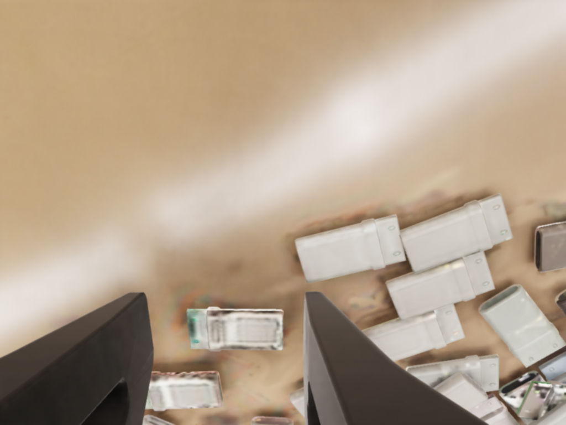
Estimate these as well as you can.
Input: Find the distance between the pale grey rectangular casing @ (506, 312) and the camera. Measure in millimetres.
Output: Roughly 90mm from the viewpoint.
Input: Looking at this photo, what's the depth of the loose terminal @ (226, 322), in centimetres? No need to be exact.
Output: Maybe 9cm.
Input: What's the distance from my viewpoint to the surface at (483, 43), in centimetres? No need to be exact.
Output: It's 7cm away.
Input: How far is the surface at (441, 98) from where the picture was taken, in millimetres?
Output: Around 78mm.
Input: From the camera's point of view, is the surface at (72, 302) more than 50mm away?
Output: yes
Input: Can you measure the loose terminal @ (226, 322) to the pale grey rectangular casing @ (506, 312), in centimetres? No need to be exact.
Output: They're about 5cm apart.
